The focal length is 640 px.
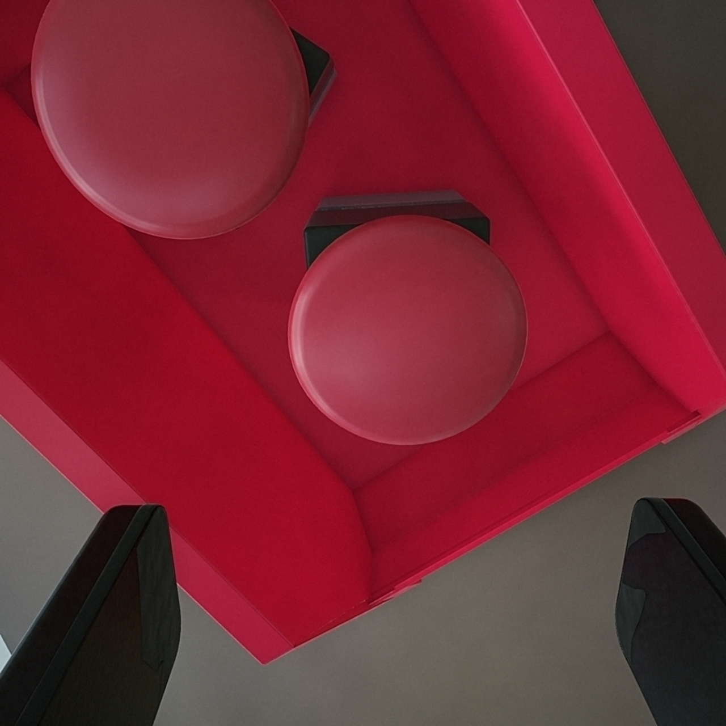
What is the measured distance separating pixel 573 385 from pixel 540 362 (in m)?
0.011

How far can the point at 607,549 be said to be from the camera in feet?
0.692

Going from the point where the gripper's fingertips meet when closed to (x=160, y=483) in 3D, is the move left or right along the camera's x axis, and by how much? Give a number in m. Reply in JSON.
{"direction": "left", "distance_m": 0.043}

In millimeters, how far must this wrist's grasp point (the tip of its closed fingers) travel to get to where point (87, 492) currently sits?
62

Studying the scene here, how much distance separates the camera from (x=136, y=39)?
86 millimetres

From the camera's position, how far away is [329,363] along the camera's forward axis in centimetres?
10.5

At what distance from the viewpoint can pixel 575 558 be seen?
21.2 centimetres

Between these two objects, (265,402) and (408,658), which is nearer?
(265,402)

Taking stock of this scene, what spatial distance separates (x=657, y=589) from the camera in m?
0.070

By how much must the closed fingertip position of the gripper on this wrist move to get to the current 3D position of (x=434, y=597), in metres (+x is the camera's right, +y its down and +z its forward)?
(0.020, 0.057, 0.135)

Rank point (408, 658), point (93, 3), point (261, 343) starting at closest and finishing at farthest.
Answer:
point (93, 3) → point (261, 343) → point (408, 658)

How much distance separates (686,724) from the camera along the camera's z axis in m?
0.064

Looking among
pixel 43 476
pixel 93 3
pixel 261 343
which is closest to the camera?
pixel 93 3

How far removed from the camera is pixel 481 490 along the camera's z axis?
17.6cm

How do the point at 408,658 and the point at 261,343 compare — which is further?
the point at 408,658

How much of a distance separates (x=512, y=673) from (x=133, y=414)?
0.178m

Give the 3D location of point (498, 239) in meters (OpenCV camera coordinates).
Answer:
(0.036, -0.033, 0.169)

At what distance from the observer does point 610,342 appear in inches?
6.95

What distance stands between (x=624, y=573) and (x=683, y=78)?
0.436ft

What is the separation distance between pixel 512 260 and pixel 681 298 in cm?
7.2

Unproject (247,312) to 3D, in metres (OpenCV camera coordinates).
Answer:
(-0.032, -0.014, 0.176)

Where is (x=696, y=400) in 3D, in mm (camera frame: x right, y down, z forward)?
(71, 8, 136)

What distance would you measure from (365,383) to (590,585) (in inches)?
6.02

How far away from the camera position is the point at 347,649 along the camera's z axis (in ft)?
0.744

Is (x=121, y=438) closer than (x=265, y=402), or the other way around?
(x=121, y=438)

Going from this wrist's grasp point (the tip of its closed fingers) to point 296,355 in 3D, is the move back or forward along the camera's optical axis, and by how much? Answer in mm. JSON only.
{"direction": "forward", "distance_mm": 23}

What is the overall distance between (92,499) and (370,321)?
2.37 inches
